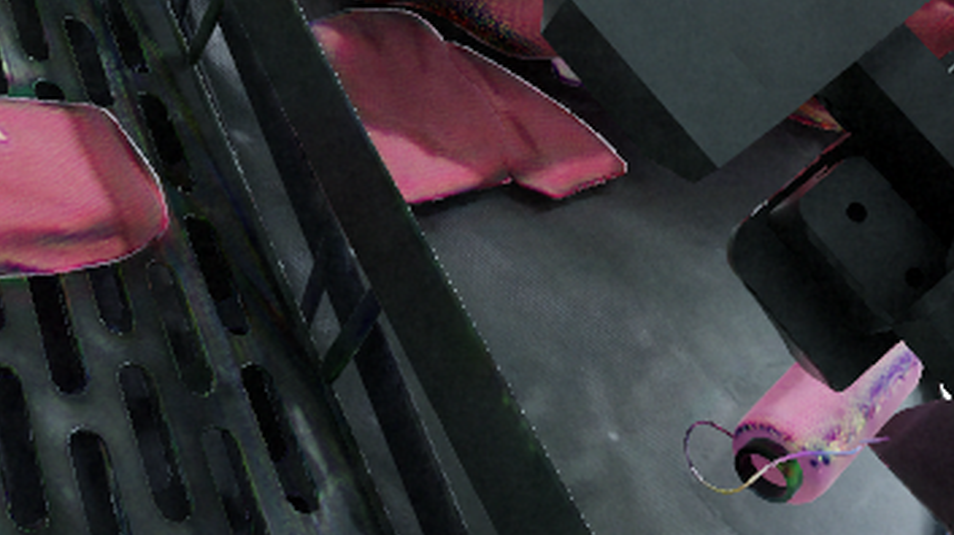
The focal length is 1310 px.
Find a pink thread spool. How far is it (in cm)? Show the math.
Position in the image: (801, 468)
Endpoints: (781, 375), (840, 474)
Apparent size = √((840 − 781)² + (474 − 375)²) = 115 px
True size ≈ 2.2 cm
Distance = focal length × true size / apparent size = 1310 × 2.2 / 115 = 25.1 cm
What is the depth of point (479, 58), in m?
0.392
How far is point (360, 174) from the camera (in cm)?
26.5
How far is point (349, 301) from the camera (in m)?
0.280
